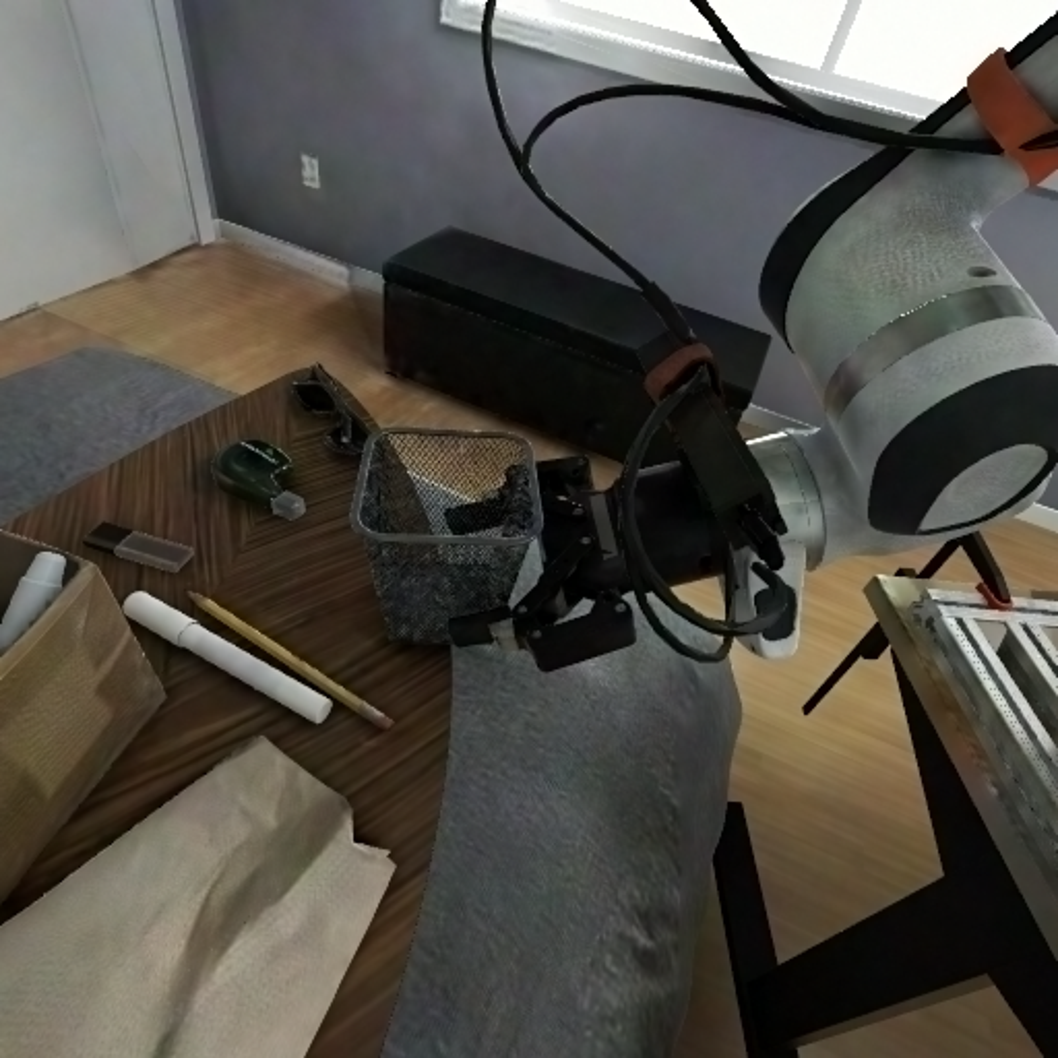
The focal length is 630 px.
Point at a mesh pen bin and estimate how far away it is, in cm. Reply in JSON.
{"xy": [375, 505], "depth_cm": 36.9}
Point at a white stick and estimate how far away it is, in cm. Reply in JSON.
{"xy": [137, 606], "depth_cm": 37.5}
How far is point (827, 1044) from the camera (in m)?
1.057
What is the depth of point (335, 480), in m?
0.500
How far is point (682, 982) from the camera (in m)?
0.832
